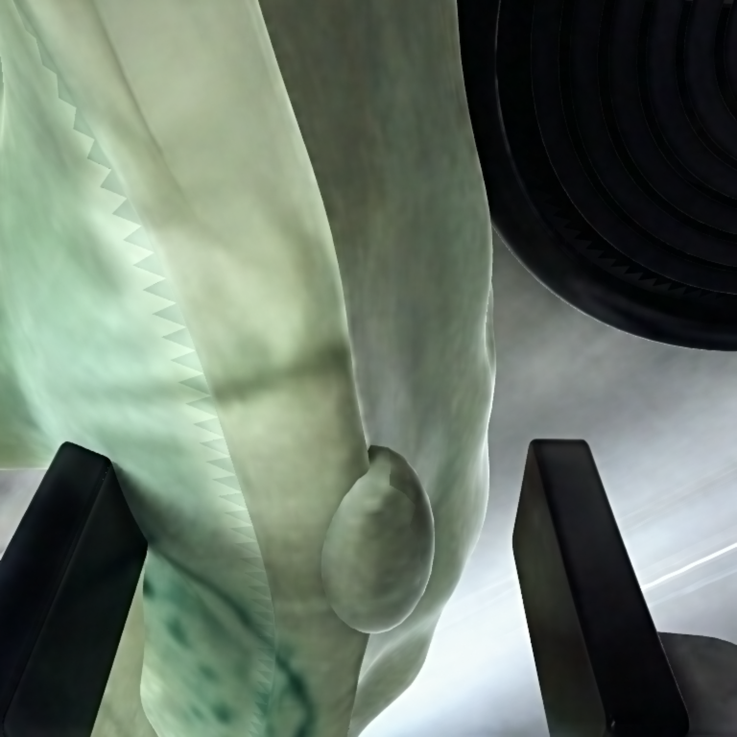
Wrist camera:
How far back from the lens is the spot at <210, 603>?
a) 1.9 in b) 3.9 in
b

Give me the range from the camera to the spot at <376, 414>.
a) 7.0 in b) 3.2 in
b

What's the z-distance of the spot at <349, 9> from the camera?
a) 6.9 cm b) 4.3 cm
a

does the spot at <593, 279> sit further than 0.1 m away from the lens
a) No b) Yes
b

